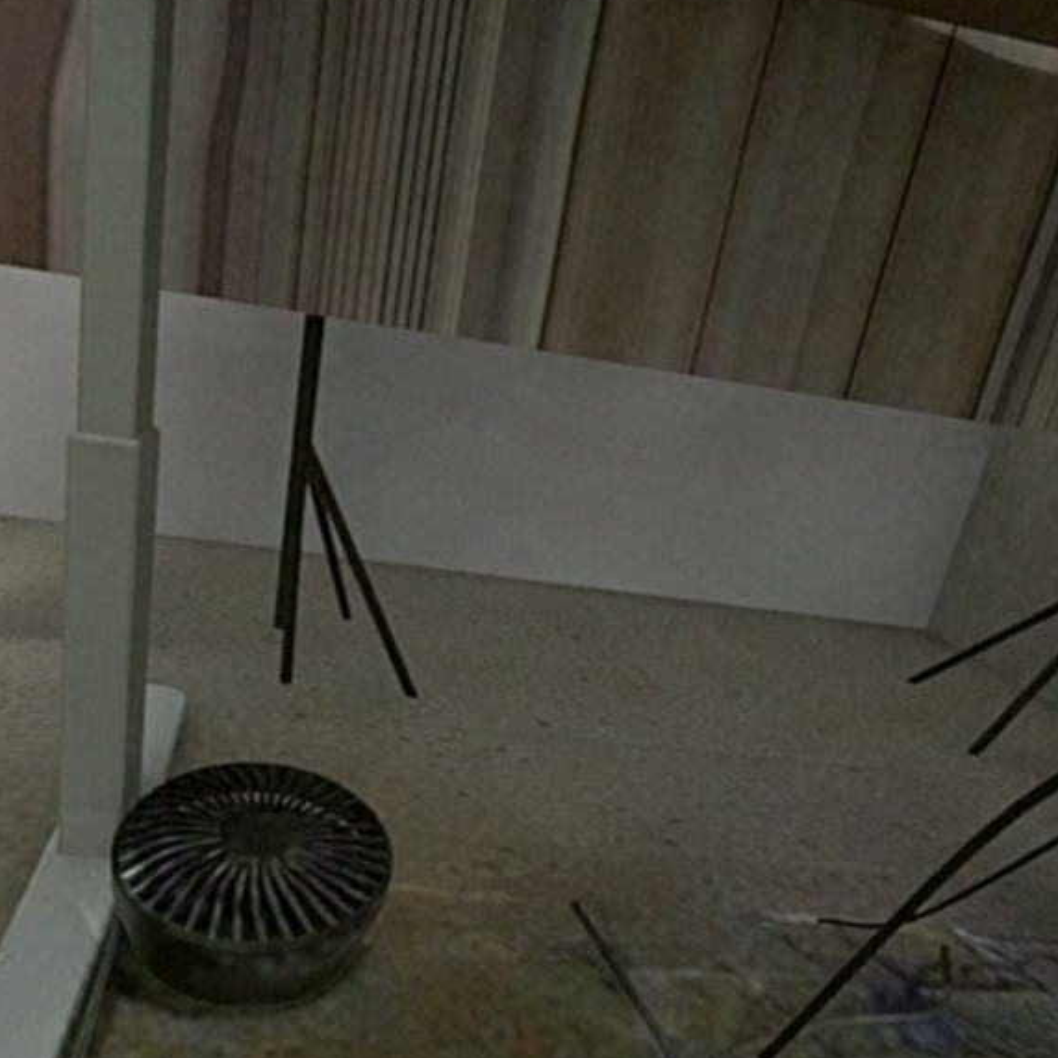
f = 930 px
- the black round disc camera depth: 25.5 in
